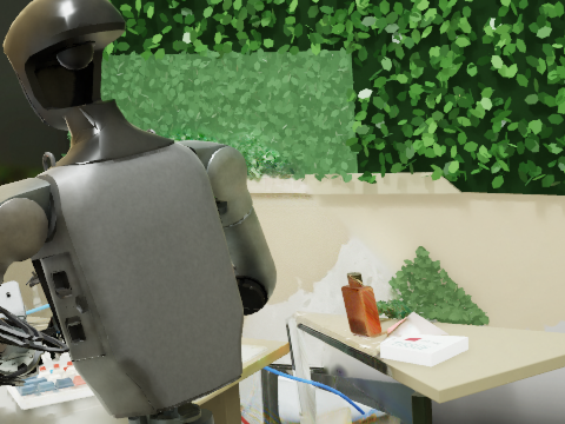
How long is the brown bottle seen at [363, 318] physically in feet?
0.3 ft

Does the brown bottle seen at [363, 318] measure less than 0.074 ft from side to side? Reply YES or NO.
NO

